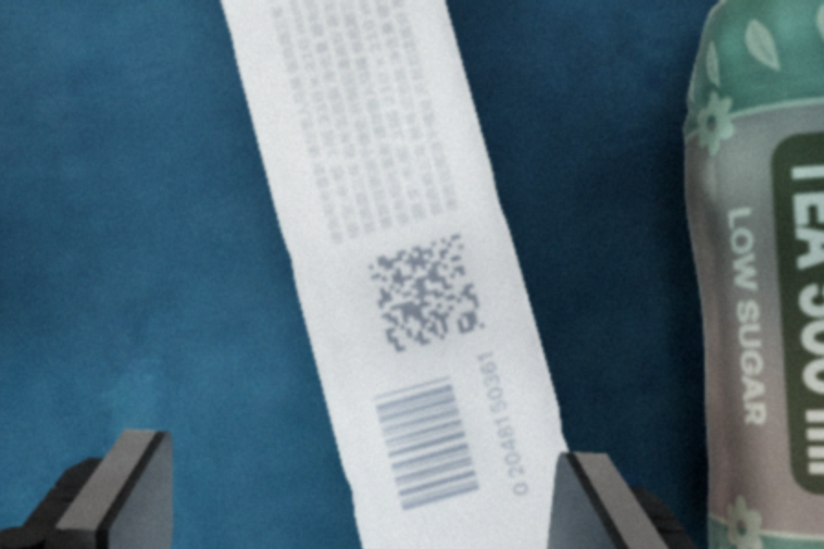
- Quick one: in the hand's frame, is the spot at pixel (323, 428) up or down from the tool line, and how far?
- Shift 1.4 inches down.
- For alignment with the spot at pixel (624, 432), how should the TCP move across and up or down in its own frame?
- You'd move 3.0 inches right and 1.3 inches down.
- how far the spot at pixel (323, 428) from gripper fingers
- 5.1 inches.
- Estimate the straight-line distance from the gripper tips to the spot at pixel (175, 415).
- 5.5 inches.
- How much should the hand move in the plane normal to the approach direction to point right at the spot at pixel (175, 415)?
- Go 2.2 inches left and 1.3 inches down.
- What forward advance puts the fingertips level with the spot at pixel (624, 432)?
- 4.8 inches forward.
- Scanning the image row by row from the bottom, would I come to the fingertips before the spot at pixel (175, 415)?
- Yes.
